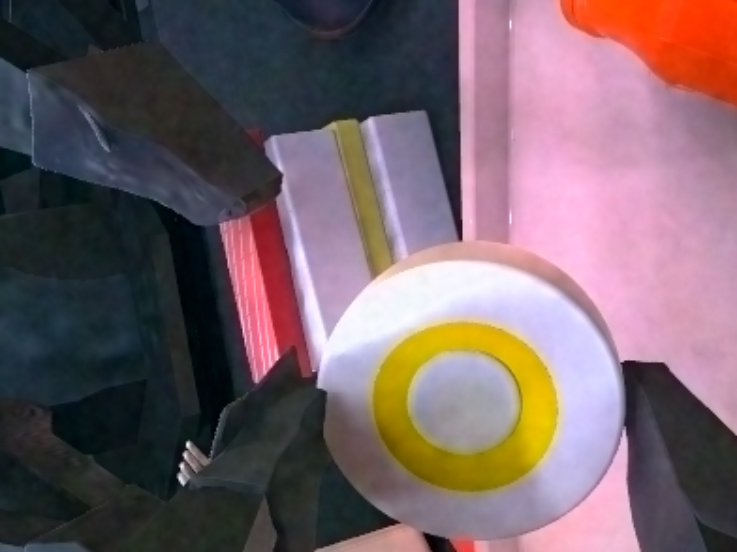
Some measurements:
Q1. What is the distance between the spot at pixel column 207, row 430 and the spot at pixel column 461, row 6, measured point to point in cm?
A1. 29.6 cm

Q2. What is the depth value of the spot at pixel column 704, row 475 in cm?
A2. 12.3 cm

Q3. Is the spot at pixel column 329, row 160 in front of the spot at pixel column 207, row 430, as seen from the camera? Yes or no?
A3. Yes

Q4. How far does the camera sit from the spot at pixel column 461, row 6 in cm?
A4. 32.1 cm

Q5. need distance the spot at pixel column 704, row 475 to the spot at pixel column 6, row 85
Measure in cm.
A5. 10.4 cm

